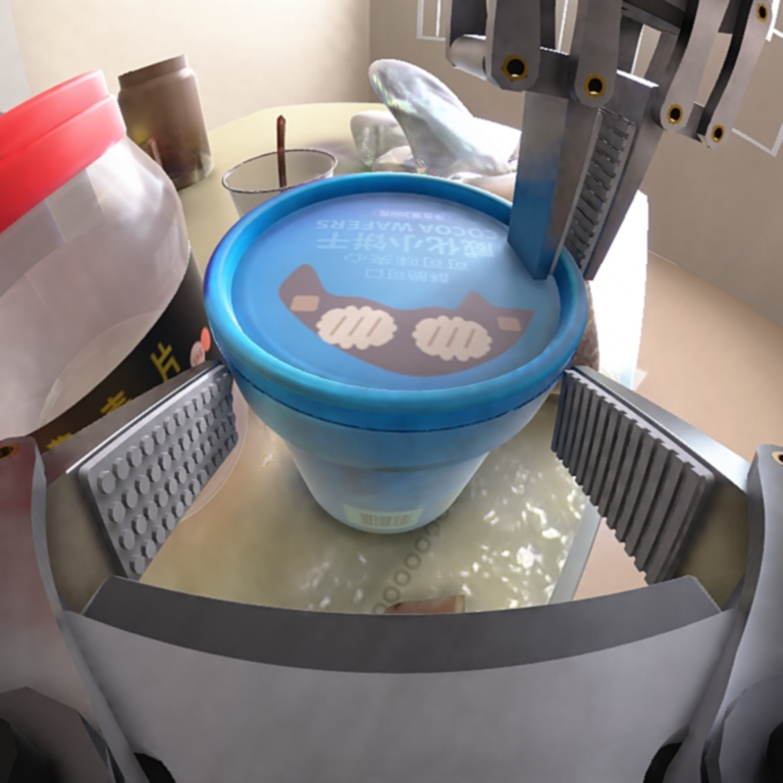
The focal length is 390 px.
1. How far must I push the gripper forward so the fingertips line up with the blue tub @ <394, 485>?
0.7 centimeters
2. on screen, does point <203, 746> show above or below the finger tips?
below
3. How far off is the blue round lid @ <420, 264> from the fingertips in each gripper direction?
0.7 centimeters right; 3.4 centimeters up; 2.0 centimeters forward
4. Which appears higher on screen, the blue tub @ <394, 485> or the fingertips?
the fingertips
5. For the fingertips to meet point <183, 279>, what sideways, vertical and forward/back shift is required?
8.2 centimeters left; 3.2 centimeters up; 3.8 centimeters forward
